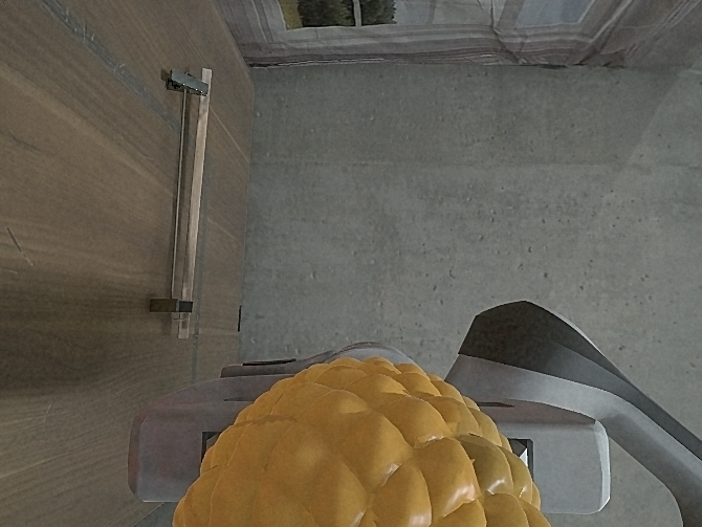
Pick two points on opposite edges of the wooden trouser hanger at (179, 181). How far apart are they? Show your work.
Real size ≈ 29.6 cm
Edge pixels: (169, 315), (188, 71)
Apparent size = √((188 − 169)² + (315 − 71)²) = 245 px
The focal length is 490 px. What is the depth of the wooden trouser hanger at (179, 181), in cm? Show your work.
Distance = focal length × real size / apparent size = 490 × 29.6 / 245 = 59.2 cm
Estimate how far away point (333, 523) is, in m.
0.080
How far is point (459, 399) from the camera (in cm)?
12.2
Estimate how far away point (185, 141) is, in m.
0.674
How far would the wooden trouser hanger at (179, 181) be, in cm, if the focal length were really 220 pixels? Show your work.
Distance = focal length × real size / apparent size = 220 × 29.6 / 245 = 26.6 cm
